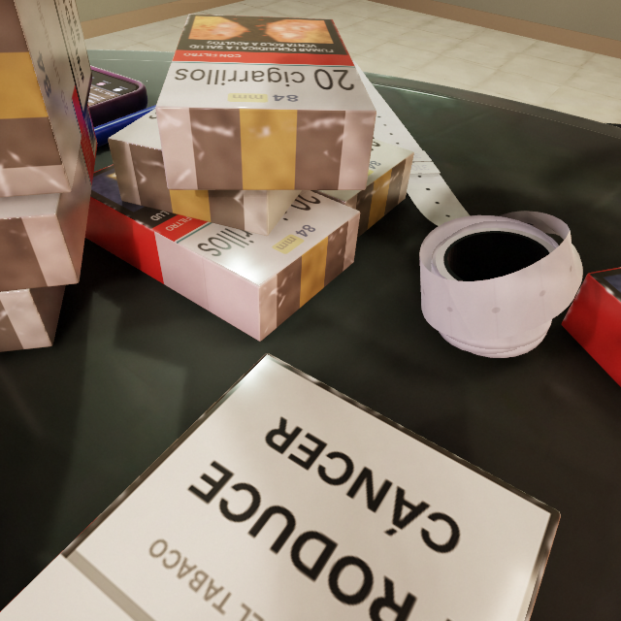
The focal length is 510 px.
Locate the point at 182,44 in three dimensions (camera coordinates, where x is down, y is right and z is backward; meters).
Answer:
(-0.084, -0.040, -0.161)

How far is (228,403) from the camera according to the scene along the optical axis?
3.39 inches

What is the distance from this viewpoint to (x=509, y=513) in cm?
7.4

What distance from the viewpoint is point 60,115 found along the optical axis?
0.436 feet

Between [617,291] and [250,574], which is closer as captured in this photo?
[250,574]

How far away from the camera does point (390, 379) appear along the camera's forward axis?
15.2 cm

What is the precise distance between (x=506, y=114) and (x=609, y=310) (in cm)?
20.8

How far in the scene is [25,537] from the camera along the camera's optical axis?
0.11 metres

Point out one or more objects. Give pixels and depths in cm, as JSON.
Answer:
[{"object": "perforated strip roll", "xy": [499, 304], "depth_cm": 13.7}]

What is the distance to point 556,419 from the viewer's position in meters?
0.14

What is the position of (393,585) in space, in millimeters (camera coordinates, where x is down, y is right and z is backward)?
(36, 11, -66)

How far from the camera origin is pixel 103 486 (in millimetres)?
123

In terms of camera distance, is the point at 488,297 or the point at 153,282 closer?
the point at 488,297

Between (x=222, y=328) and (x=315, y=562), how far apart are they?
105mm

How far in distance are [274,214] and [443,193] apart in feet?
0.34

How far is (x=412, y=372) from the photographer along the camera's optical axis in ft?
0.51

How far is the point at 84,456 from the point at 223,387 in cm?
4.0

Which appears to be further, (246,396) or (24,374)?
(24,374)
